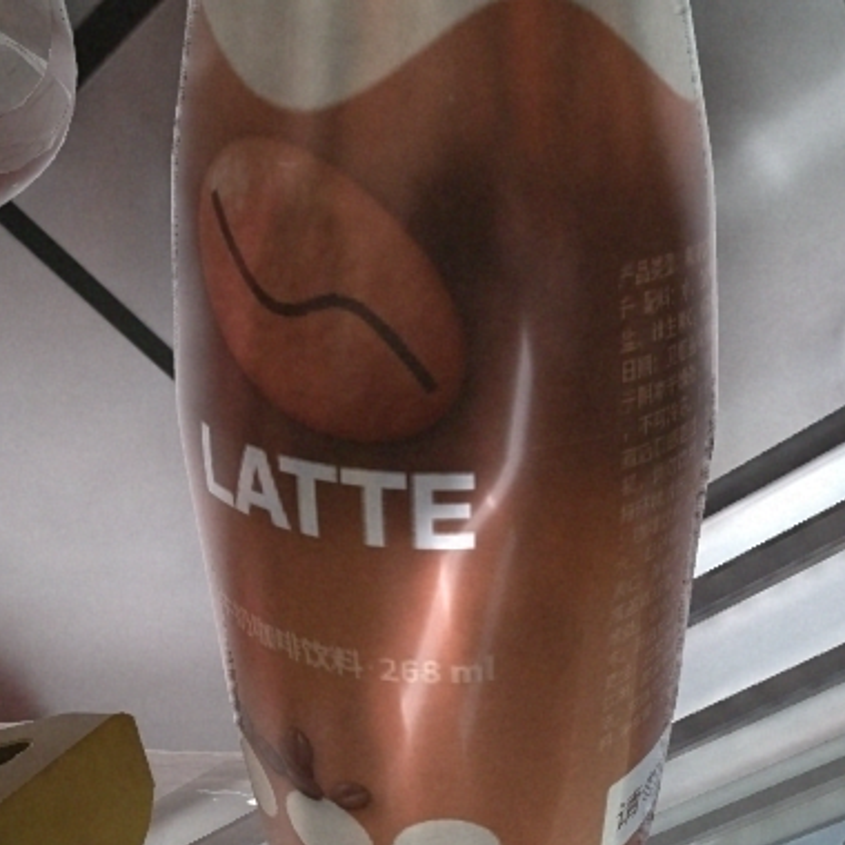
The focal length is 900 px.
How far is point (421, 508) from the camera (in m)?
0.076
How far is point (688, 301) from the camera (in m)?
0.080
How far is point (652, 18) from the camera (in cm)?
7.0
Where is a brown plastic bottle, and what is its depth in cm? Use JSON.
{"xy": [416, 468], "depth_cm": 7.5}
